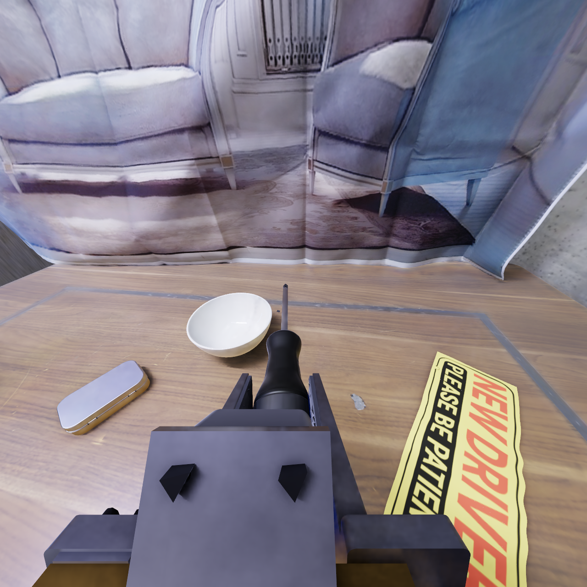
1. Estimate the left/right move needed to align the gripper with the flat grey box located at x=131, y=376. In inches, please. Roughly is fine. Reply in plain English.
It comes to 9 in left.
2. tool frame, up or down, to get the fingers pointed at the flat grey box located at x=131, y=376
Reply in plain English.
Shift down.
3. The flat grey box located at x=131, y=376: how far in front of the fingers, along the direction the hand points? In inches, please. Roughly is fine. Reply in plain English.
That'd be 7 in.
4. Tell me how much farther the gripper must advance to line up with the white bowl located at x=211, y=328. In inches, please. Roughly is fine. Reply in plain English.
10 in or so.
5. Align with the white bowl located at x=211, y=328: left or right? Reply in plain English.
Left, that's it.
